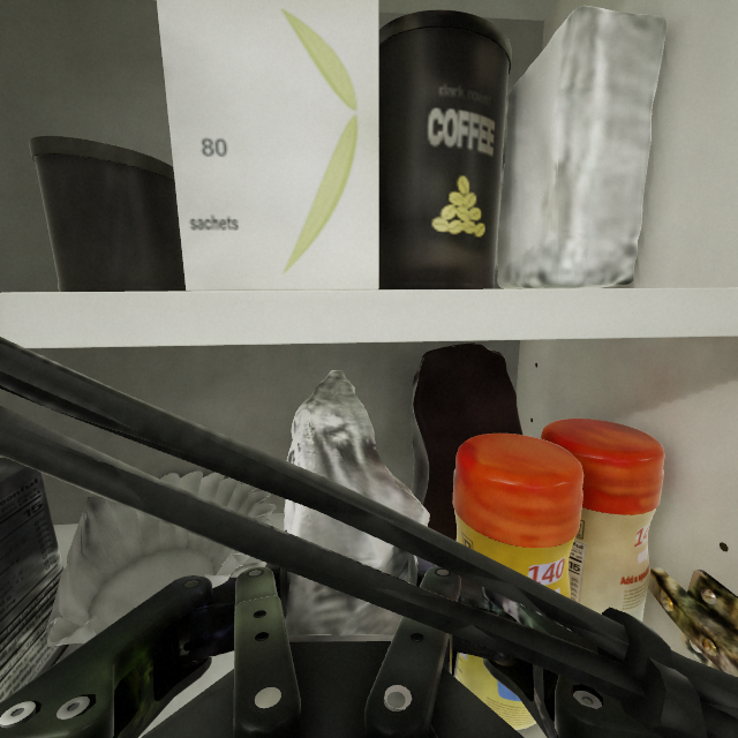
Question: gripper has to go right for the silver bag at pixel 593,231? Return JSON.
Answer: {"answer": true}

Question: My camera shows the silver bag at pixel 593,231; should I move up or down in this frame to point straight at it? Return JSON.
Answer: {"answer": "up"}

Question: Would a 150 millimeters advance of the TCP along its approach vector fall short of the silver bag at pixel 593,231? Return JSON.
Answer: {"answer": false}

